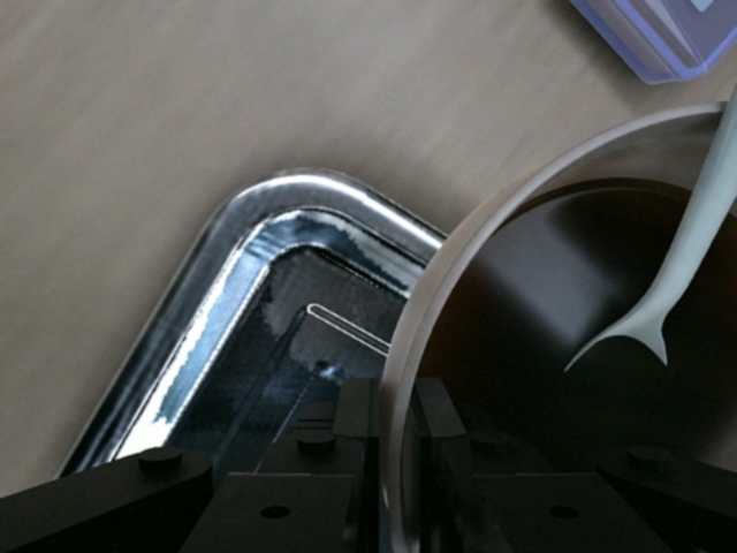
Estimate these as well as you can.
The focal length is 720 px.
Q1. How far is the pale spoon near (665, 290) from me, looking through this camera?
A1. 14 centimeters

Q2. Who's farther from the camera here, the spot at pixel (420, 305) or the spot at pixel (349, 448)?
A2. the spot at pixel (420, 305)

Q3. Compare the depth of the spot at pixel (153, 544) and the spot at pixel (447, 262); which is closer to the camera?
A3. the spot at pixel (153, 544)

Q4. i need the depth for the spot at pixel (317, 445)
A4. 9 centimeters

